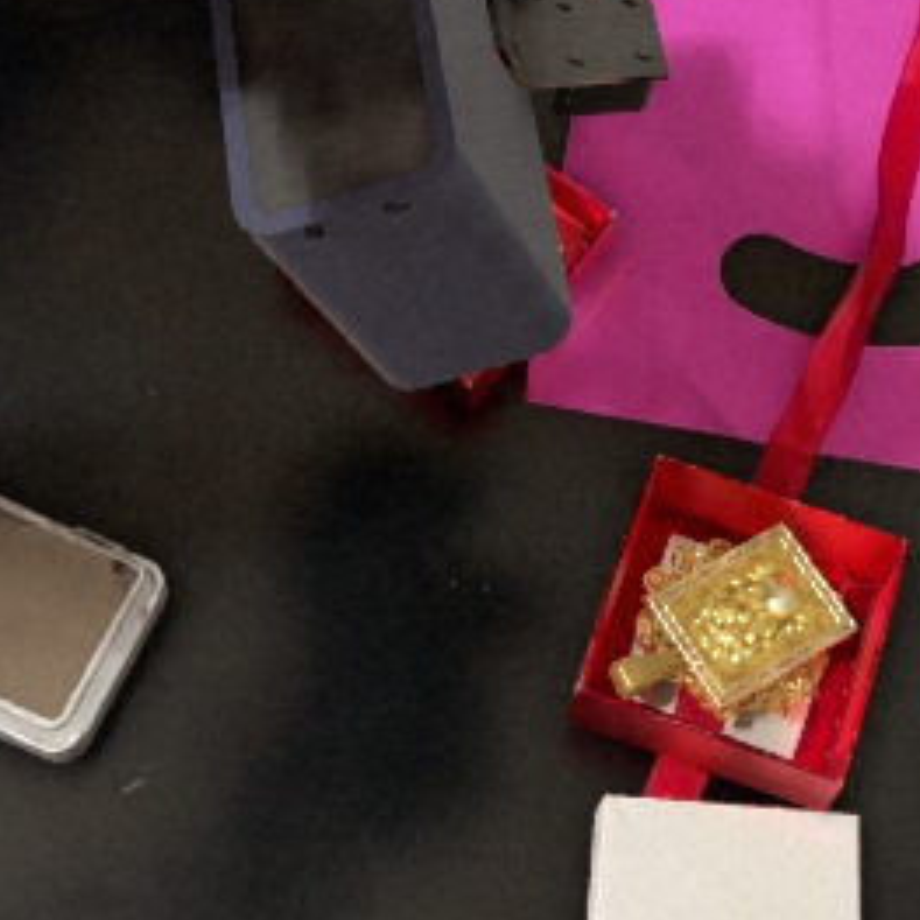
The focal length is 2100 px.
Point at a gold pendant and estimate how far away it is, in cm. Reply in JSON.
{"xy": [743, 617], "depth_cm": 60.1}
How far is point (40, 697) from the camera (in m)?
0.586
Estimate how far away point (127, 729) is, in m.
0.599
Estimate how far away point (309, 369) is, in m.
0.661
